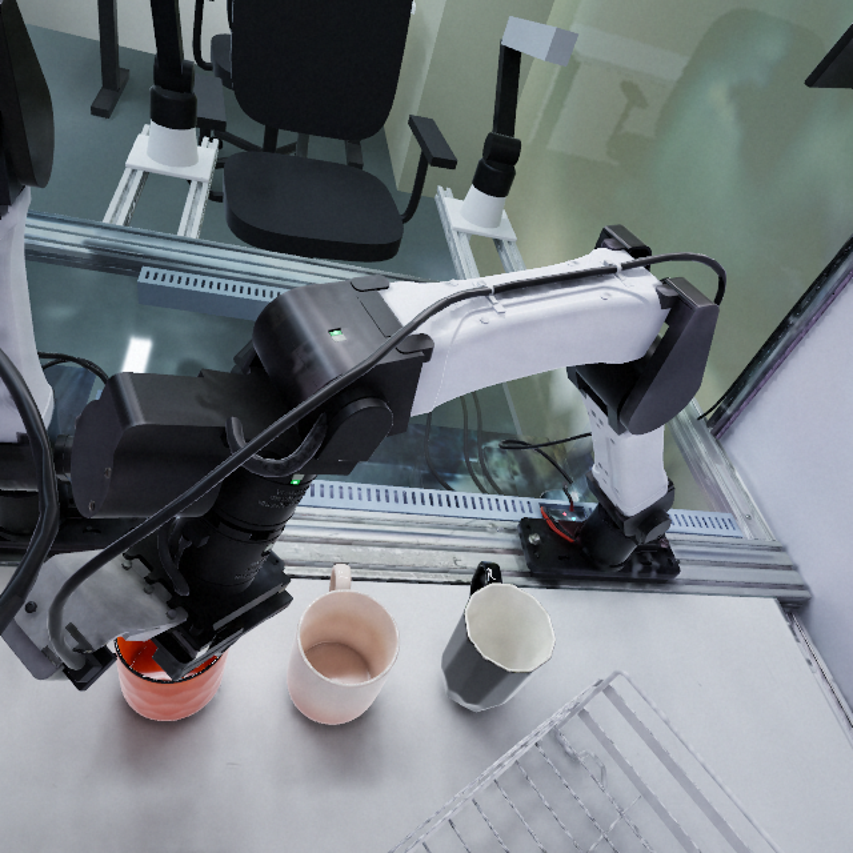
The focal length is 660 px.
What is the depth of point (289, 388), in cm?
31.8
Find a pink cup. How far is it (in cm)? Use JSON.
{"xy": [319, 680], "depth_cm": 53.0}
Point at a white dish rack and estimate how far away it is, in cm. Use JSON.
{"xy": [644, 735], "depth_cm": 55.1}
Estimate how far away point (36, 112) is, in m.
0.390
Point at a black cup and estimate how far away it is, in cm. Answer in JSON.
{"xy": [520, 635], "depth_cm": 63.4}
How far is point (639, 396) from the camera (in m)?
0.451
